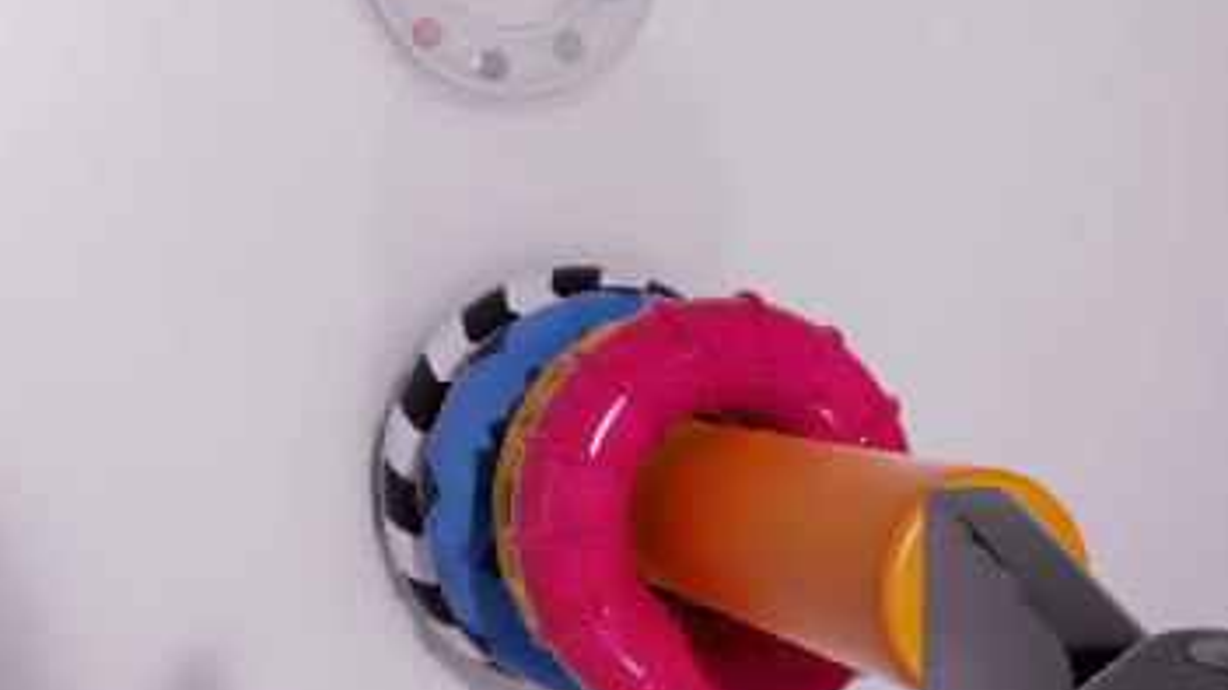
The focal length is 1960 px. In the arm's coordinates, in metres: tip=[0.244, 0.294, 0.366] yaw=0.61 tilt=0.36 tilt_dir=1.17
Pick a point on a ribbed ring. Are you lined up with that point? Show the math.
Ribbed ring: pixel (579, 520)
Spot straight below the gripper: (11, 354)
Error right in the picture ≈ 0.104 m
Error up in the picture ≈ -0.030 m
Picture right, in the arm's axes = (cos(yaw), sin(yaw)) = (cos(0.61), sin(0.61)) = (0.820, 0.573)
Picture up, in the arm's axes = (-sin(yaw), cos(yaw)) = (-0.573, 0.820)
Move = error right × picture right + error up × picture up = 0.104 × (0.820, 0.573) + (-0.030) × (-0.573, 0.820) = (0.102, 0.035) m
Goal = tip + move = (0.244, 0.294) + (0.102, 0.035) = (0.346, 0.329) m
Length of the move = √(0.102² + 0.035²) = 0.108 m
Lined up (within 0.02 m)? 0.108 ≥ 0.02, so no
